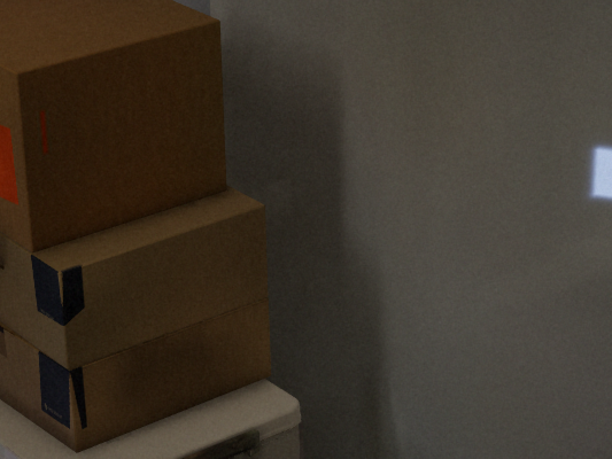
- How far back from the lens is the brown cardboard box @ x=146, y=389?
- 2.00 m.
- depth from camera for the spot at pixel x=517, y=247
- Somewhere near 1.97 m.
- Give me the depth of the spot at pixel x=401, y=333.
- Depth: 2.16 m.
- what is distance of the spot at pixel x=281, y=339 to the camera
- 2.33 m.
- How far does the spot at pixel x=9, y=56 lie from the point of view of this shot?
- Looks like 1.89 m.
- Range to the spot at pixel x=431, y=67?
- Close to 2.00 m.
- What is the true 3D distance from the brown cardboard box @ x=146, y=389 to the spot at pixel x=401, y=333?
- Looks like 0.32 m.
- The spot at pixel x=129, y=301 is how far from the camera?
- It's about 1.95 m away.
